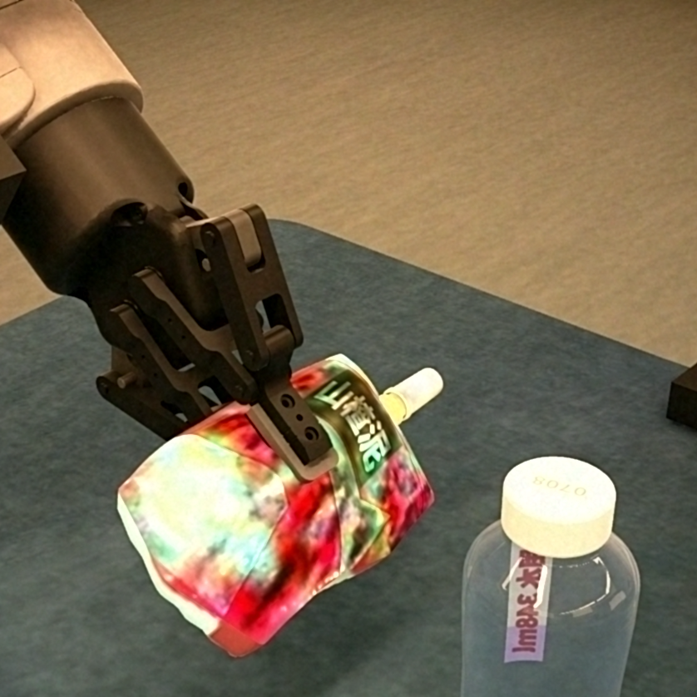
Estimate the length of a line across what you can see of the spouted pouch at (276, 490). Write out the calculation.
True size ~ 8.4 cm
Edges: (219, 410), (341, 581)
Apparent size = sqrt((341 - 219)**2 + (581 - 410)**2) = 210 px
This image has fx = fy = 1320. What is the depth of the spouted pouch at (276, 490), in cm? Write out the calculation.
Depth = focal length * true size / apparent size = 1320 * 8.4 / 210 = 52.8 cm
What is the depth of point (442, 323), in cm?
88.5
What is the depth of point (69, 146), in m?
0.517
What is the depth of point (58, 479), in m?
0.747
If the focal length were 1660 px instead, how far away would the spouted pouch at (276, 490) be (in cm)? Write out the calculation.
Depth = focal length * true size / apparent size = 1660 * 8.4 / 210 = 66.4 cm
